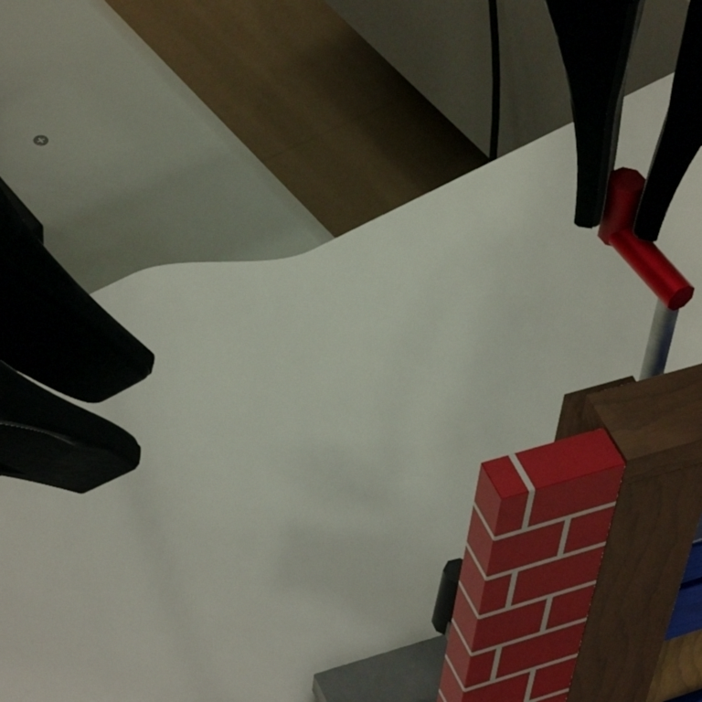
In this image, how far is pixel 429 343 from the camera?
0.872 m

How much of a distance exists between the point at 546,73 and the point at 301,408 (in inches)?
36.25

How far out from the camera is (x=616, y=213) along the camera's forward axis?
632mm

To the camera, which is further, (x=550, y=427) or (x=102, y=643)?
(x=550, y=427)

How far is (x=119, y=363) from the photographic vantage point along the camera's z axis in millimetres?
532

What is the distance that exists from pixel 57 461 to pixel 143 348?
0.104 ft

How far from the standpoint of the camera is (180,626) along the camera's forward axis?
2.573 ft

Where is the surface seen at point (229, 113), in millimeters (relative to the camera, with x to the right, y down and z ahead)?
(-97, -189, 2014)

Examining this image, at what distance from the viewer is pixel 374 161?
199.1 cm

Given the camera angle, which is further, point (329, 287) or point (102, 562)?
point (329, 287)

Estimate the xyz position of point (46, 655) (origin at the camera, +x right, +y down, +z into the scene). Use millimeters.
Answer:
(-93, 93, 773)

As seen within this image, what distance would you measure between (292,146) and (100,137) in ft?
1.988

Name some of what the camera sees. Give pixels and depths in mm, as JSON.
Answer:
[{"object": "red bent cylinder", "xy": [611, 222], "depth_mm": 635}]

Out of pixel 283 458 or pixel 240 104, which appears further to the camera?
pixel 240 104

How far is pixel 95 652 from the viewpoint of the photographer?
77.5 cm

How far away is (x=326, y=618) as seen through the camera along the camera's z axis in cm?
79.1

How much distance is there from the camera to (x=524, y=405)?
2.808 ft

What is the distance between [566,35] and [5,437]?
6.90 inches
